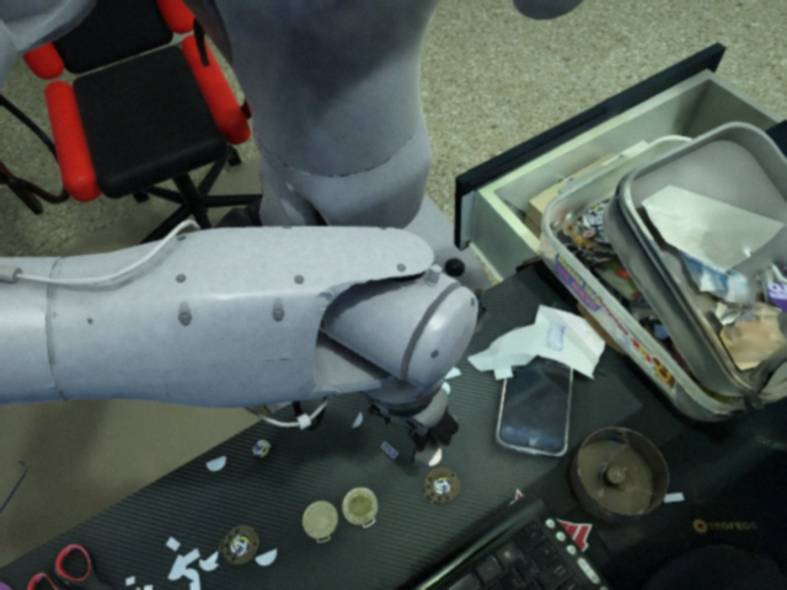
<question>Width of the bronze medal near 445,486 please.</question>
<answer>Roughly 37 mm.</answer>
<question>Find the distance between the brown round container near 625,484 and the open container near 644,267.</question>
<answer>Roughly 223 mm.</answer>
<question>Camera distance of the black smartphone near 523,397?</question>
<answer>Roughly 625 mm.</answer>
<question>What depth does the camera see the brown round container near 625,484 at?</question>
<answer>Roughly 573 mm.</answer>
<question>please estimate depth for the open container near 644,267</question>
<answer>Roughly 569 mm.</answer>
